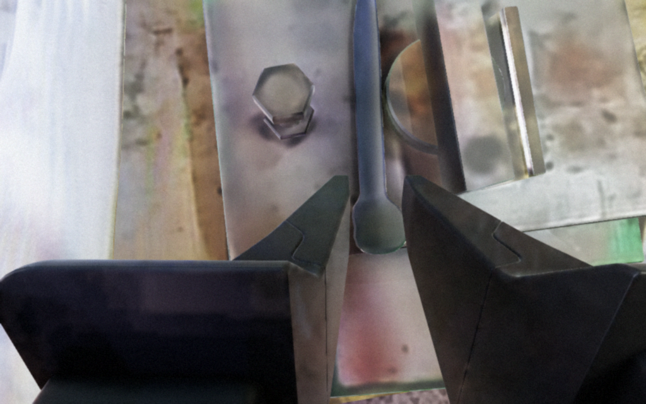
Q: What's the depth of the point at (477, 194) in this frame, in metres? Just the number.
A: 0.133
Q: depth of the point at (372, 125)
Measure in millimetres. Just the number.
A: 131
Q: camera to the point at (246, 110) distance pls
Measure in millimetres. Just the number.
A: 136
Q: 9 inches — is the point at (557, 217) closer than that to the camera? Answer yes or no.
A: Yes.
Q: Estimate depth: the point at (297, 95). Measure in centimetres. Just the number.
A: 11.3
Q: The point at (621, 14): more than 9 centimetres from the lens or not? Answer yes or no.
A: Yes.
